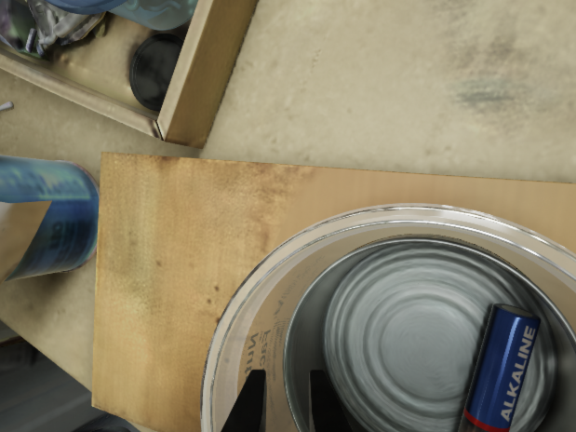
Q: Is the surface at (490, 372) located more distant from the camera compared to the surface at (12, 43)?
A: no
Q: Determine whether the battery at pixel (484, 398) or the surface at (230, 249) is closer to the camera.
A: the battery at pixel (484, 398)
Q: The surface at (206, 149) closer than 10 centimetres to the lens?
A: no
Q: what's the real distance the surface at (230, 249) to the battery at pixel (484, 398)
Answer in centimetres. Spell it out.
A: twelve centimetres
Q: The surface at (28, 278) and the surface at (12, 43): distance (centimetres)? Spell it out.
A: fourteen centimetres
Q: What's the depth of the surface at (93, 37) in this frame (centimetres)? Spell it out.
A: twenty-four centimetres
